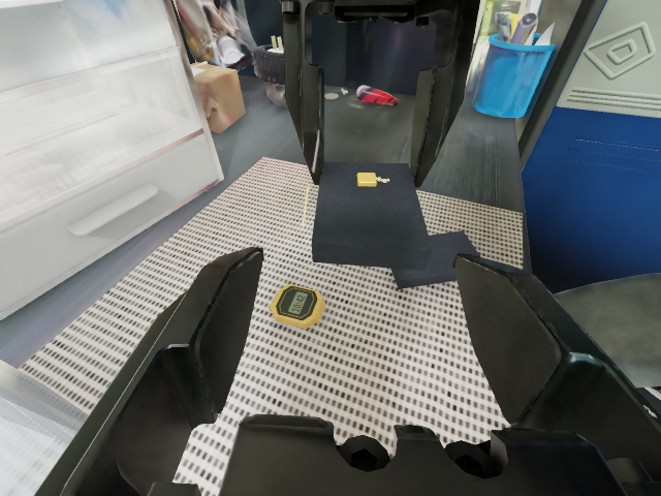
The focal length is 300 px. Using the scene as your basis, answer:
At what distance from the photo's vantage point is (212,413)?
7.2 cm

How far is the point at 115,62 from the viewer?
0.229m

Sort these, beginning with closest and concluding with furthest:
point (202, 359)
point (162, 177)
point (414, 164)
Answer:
point (202, 359), point (414, 164), point (162, 177)

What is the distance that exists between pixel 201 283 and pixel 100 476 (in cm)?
3.8

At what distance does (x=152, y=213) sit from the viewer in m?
0.299

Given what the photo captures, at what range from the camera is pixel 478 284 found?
0.090m

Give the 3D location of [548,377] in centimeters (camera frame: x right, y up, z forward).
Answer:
(4.4, -2.6, 6.1)

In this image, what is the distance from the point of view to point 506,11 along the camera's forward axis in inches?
20.29

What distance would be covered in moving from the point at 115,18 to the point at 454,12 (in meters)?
0.238

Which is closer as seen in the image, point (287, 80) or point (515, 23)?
point (287, 80)

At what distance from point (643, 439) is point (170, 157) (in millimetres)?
339

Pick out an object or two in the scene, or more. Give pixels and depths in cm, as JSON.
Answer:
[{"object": "red toy", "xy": [371, 96], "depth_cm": 51.8}, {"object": "blue mesh container", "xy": [515, 68], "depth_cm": 43.4}, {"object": "purple-grey pen", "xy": [522, 34], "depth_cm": 40.2}, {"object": "black box", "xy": [390, 224], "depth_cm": 12.6}, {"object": "gold digital watch", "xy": [311, 305], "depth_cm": 22.9}]

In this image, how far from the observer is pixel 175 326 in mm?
62

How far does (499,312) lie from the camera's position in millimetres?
78

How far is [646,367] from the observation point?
239 mm

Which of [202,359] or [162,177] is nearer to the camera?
[202,359]

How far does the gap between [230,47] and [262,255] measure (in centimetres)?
49.3

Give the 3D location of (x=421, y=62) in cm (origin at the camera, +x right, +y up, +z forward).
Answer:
(15.4, 31.1, 51.2)
